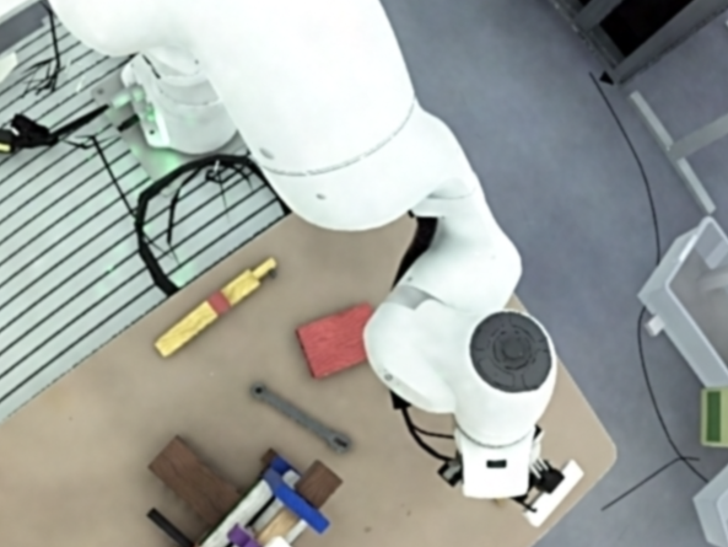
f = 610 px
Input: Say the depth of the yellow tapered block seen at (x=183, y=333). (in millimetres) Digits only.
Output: 762
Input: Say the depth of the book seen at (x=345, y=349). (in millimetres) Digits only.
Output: 804
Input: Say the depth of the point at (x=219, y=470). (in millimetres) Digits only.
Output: 752
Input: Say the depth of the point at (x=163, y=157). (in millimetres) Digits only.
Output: 940
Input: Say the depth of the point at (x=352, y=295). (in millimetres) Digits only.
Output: 839
